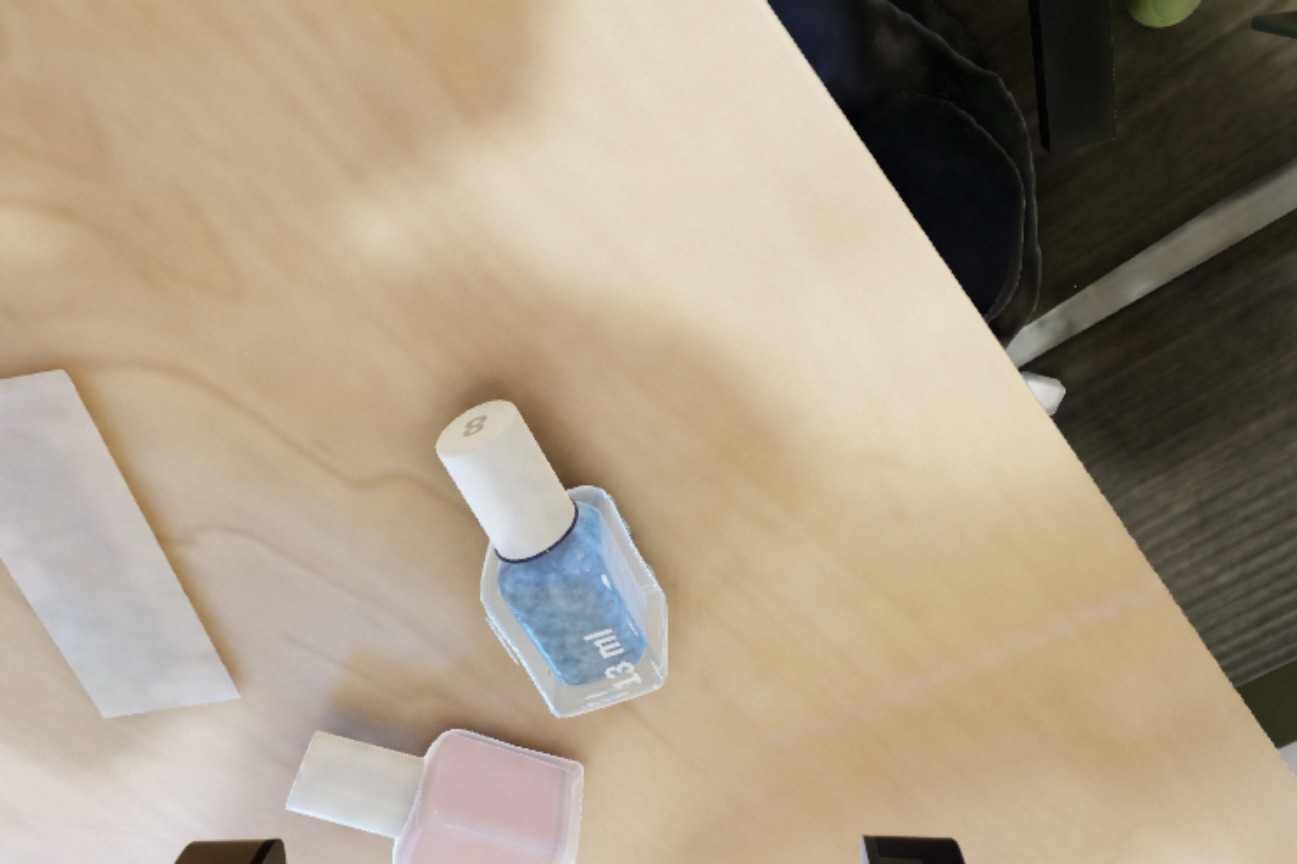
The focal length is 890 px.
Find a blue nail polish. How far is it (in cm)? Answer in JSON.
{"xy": [589, 596], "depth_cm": 17.7}
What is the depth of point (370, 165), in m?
0.166
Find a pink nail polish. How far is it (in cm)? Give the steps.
Pixel: (460, 836)
Edge pixels: (413, 801), (578, 847)
Span in pixels = sqrt((578 - 413)^2 + (847 - 801)^2) = 171 px
Physical span ≈ 4.1 cm
Distance = focal length * physical span / span in pixels = 890 * 4.1 / 171 = 21.3 cm
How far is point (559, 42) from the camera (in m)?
0.157
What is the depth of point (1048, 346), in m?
1.048
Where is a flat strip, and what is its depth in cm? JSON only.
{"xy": [123, 652], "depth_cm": 21.2}
